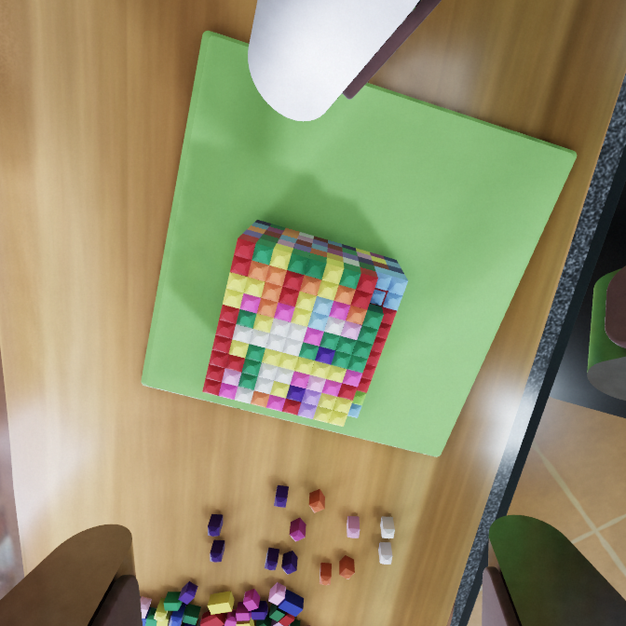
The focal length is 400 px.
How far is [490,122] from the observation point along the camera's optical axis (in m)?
0.19

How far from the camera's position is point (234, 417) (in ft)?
0.89

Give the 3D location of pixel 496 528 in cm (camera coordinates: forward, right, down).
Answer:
(11.5, 5.2, 5.8)

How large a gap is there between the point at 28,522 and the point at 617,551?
1.20 m

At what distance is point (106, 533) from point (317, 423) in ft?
0.50

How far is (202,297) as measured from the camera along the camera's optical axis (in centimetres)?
23.4

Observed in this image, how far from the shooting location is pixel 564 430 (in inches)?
33.16

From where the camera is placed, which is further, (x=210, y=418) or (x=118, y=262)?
(x=210, y=418)

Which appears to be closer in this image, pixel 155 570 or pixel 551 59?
pixel 551 59

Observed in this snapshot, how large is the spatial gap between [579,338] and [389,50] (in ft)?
1.70

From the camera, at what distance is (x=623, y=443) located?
0.85 m

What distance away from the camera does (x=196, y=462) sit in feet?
0.94

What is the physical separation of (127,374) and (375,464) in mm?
172

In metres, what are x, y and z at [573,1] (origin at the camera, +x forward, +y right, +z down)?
(0.167, 0.125, -0.150)

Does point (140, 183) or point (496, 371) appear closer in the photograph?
point (140, 183)

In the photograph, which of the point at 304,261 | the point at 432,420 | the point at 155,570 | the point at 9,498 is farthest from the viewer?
the point at 9,498

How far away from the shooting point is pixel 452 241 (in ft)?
0.70

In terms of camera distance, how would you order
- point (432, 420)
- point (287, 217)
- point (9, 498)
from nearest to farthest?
point (287, 217) → point (432, 420) → point (9, 498)

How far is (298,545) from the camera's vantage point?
0.32 m

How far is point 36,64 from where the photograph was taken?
0.633ft

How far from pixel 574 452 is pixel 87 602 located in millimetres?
1003

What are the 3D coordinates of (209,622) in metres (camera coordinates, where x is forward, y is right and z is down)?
(0.337, -0.076, 0.229)

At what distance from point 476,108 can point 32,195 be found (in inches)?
9.47
